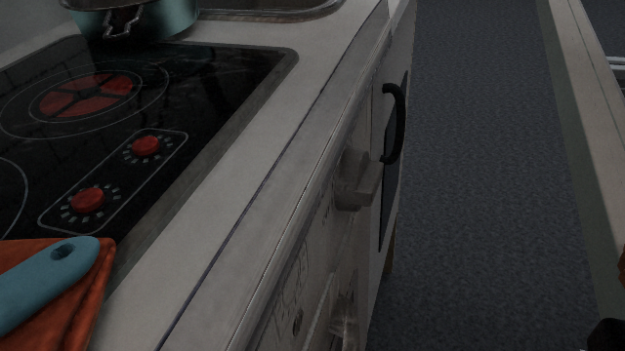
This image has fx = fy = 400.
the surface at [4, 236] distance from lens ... 147 millimeters
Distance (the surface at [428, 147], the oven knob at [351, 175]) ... 1041 millimeters
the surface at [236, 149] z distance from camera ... 185 millimeters
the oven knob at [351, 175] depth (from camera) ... 238 millimeters
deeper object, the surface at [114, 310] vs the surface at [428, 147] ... the surface at [428, 147]
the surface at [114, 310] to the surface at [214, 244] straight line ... 37 millimeters
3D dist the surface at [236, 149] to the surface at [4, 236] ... 93 millimeters
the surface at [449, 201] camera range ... 1041 millimeters
